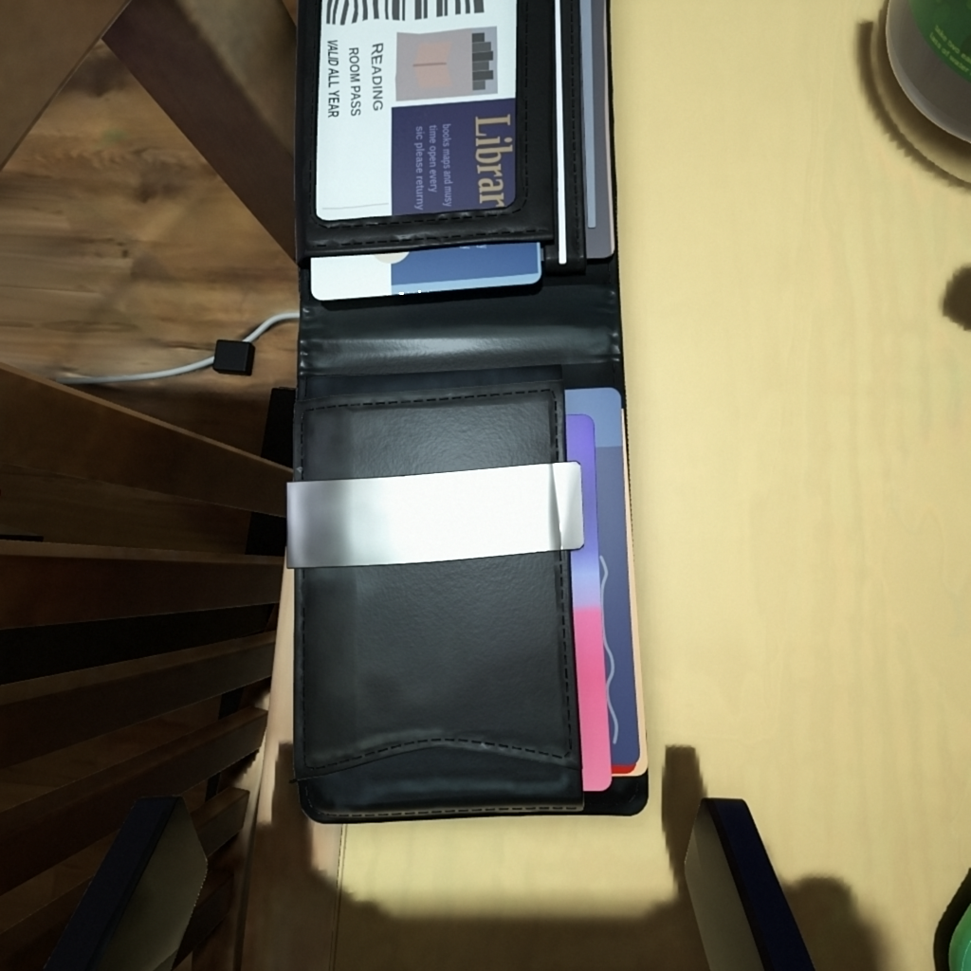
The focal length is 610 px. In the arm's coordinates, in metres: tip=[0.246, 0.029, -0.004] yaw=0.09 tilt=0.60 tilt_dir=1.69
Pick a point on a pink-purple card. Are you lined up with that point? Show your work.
Pink-purple card: at (595, 759)
Spot straight below the gripper: (455, 735)
Error right in the picture ≈ 0.031 m
Error up in the picture ≈ -0.005 m
Picture right, in the arm's axes = (cos(yaw), sin(yaw)) = (cos(0.09), sin(0.09)) = (0.996, 0.090)
Picture up, in the arm's axes = (-sin(yaw), cos(yaw)) = (-0.090, 0.996)
Move = error right × picture right + error up × picture up = 0.031 × (0.996, 0.090) + (-0.005) × (-0.090, 0.996) = (0.031, -0.002) m
Goal = tip + move = (0.246, 0.029) + (0.031, -0.002) = (0.277, 0.027) m
Distance to move = √(0.031² + (-0.002)²) = 0.031 m
Lined up (within 0.02 m)? 0.031 ≥ 0.02, so no
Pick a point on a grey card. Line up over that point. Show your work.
Grey card: at (596, 247)
Spot straight below the gripper: (455, 735)
Error right in the picture ≈ 0.035 m
Error up in the picture ≈ 0.115 m
Picture right, in the arm's axes = (cos(yaw), sin(yaw)) = (cos(0.09), sin(0.09)) = (0.996, 0.090)
Picture up, in the arm's axes = (-sin(yaw), cos(yaw)) = (-0.090, 0.996)
Move = error right × picture right + error up × picture up = 0.035 × (0.996, 0.090) + 0.115 × (-0.090, 0.996) = (0.025, 0.118) m
Goal = tip + move = (0.246, 0.029) + (0.025, 0.118) = (0.271, 0.147) m
Distance to move = √(0.025² + 0.118²) = 0.121 m
Lined up before moving (within 0.02 m)? 0.121 ≥ 0.02, so no
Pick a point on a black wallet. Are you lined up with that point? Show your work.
Black wallet: at (467, 520)
Spot straight below the gripper: (455, 735)
Error right in the picture ≈ 0.003 m
Error up in the picture ≈ 0.048 m
Picture right, in the arm's axes = (cos(yaw), sin(yaw)) = (cos(0.09), sin(0.09)) = (0.996, 0.090)
Picture up, in the arm's axes = (-sin(yaw), cos(yaw)) = (-0.090, 0.996)
Move = error right × picture right + error up × picture up = 0.003 × (0.996, 0.090) + 0.048 × (-0.090, 0.996) = (-0.001, 0.048) m
Goal = tip + move = (0.246, 0.029) + (-0.001, 0.048) = (0.245, 0.077) m
Distance to move = √((-0.001)² + 0.048²) = 0.048 m
Lined up (within 0.02 m)? 0.048 ≥ 0.02, so no
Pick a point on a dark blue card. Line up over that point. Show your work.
Dark blue card: at (607, 429)
Spot straight below the gripper: (455, 735)
Error right in the picture ≈ 0.035 m
Error up in the picture ≈ 0.069 m
Picture right, in the arm's axes = (cos(yaw), sin(yaw)) = (cos(0.09), sin(0.09)) = (0.996, 0.090)
Picture up, in the arm's axes = (-sin(yaw), cos(yaw)) = (-0.090, 0.996)
Move = error right × picture right + error up × picture up = 0.035 × (0.996, 0.090) + 0.069 × (-0.090, 0.996) = (0.029, 0.072) m
Goal = tip + move = (0.246, 0.029) + (0.029, 0.072) = (0.275, 0.101) m
Distance to move = √(0.029² + 0.072²) = 0.078 m
Lined up before moving (within 0.02 m)? 0.078 ≥ 0.02, so no
